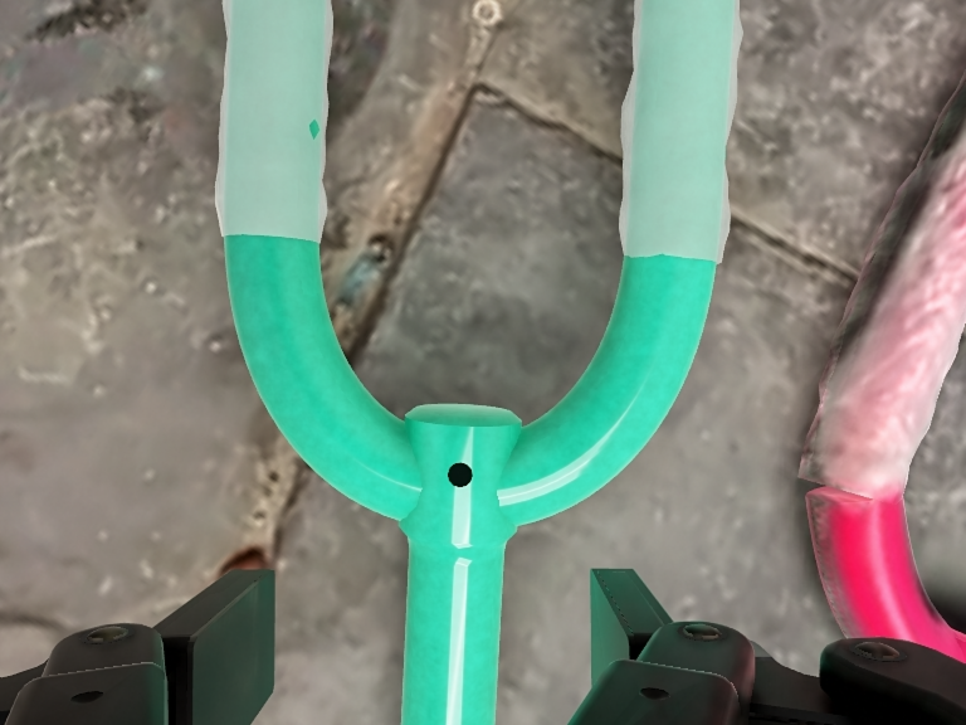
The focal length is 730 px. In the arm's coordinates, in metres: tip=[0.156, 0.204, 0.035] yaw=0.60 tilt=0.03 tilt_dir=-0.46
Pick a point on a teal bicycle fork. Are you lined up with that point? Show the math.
Teal bicycle fork: at (273, 52)
Where the gripper would land: (443, 550)
Error right in the image ~ -0.039 m
Error up in the image ~ 0.121 m
Image right, in the arm's axes = (cos(yaw), sin(yaw)) = (cos(0.60), sin(0.60)) = (0.825, 0.565)
Image up, in the arm's axes = (-sin(yaw), cos(yaw)) = (-0.565, 0.825)
Move = error right * image right + error up * image up = -0.039 * (0.825, 0.565) + 0.121 * (-0.565, 0.825) = (-0.101, 0.078) m
Goal = tip + move = (0.156, 0.204) + (-0.101, 0.078) = (0.055, 0.282) m
Length of the move = sqrt((-0.101)**2 + 0.078**2) = 0.128 m
Lined up (within 0.02 m)? 0.128 >= 0.02, so no
